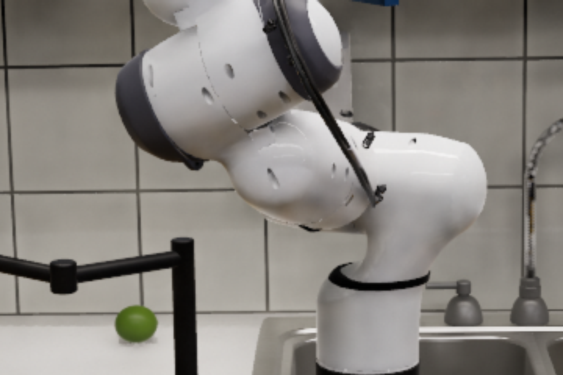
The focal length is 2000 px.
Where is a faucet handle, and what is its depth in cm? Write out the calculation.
Pixel: (460, 288)
Opposite edges: (425, 289), (470, 289)
Apparent size = 470 - 425 = 45 px
True size ≈ 6.9 cm
Distance = focal length * true size / apparent size = 2000 * 6.9 / 45 = 306.7 cm
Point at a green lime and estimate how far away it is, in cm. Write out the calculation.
Pixel: (138, 322)
Opposite edges: (117, 314), (154, 333)
Apparent size = sqrt((154 - 117)^2 + (333 - 314)^2) = 42 px
True size ≈ 6.3 cm
Distance = focal length * true size / apparent size = 2000 * 6.3 / 42 = 300.0 cm
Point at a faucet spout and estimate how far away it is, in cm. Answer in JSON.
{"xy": [527, 228], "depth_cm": 305.8}
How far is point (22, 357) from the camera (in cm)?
300.0
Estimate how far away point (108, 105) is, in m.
3.150
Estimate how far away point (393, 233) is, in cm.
206.5
